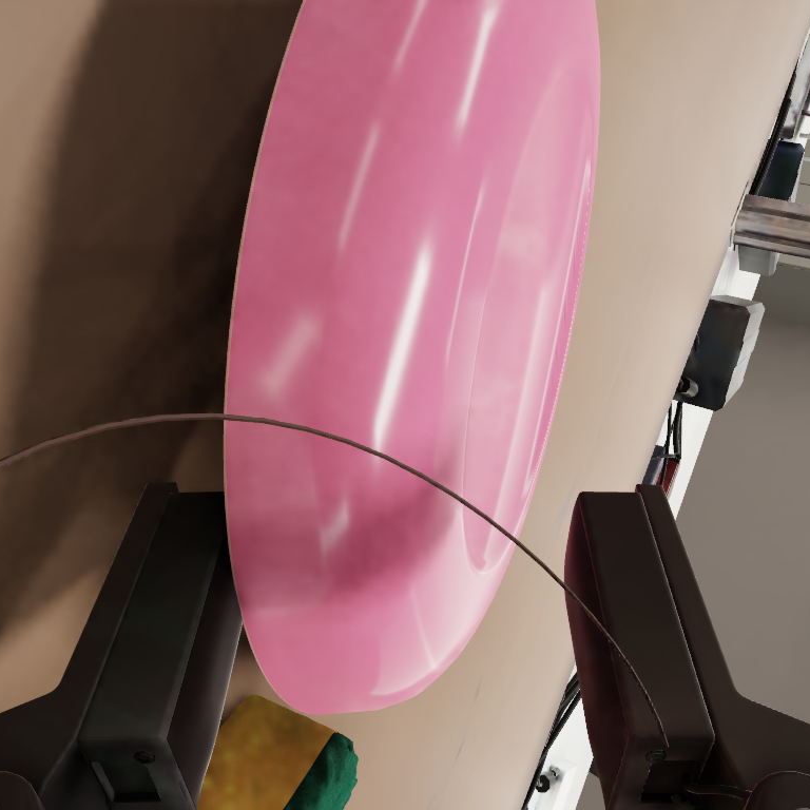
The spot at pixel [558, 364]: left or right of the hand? right
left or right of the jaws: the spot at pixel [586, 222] right
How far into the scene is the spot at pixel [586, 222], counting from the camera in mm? 240 mm
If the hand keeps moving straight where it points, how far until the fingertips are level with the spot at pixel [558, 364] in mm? 104 mm
